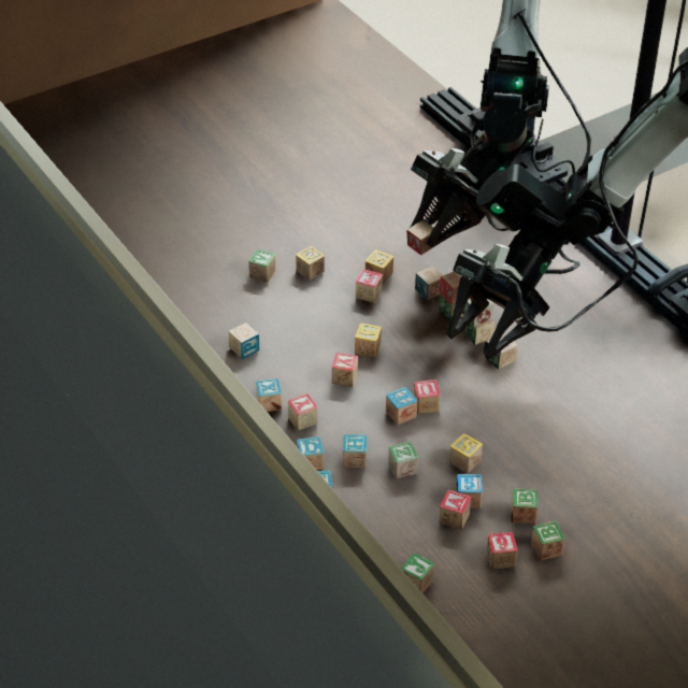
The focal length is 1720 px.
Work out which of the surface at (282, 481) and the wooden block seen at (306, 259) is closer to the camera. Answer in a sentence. The surface at (282, 481) is nearer.
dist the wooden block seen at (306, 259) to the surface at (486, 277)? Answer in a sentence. They're about 0.35 m apart.
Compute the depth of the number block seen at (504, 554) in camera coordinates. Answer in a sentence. The depth is 2.02 m.
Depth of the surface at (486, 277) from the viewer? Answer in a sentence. Its depth is about 2.14 m.
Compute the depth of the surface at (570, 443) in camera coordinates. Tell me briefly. 2.19 m.
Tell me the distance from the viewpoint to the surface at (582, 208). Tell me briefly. Roughly 2.14 m.
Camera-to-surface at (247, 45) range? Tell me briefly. 2.87 m from the camera.
